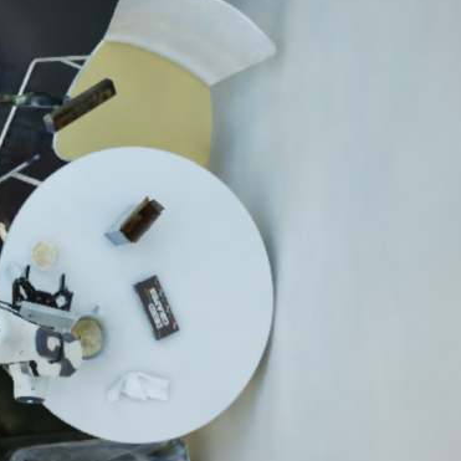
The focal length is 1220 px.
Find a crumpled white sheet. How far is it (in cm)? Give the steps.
Position in the image: (132, 385)
Opposite edges: (110, 388), (168, 385)
Apparent size = sqrt((168 - 110)**2 + (388 - 385)**2) = 58 px
True size ~ 15.0 cm
Depth = focal length * true size / apparent size = 1220 * 15.0 / 58 = 315.5 cm
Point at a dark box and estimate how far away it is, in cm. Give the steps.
Position in the image: (149, 296)
Opposite edges: (143, 279), (167, 335)
Apparent size = sqrt((167 - 143)**2 + (335 - 279)**2) = 61 px
True size ~ 15.5 cm
Depth = focal length * true size / apparent size = 1220 * 15.5 / 61 = 310.0 cm
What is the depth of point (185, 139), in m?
3.608
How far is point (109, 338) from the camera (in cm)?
305.5
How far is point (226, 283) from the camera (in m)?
3.247
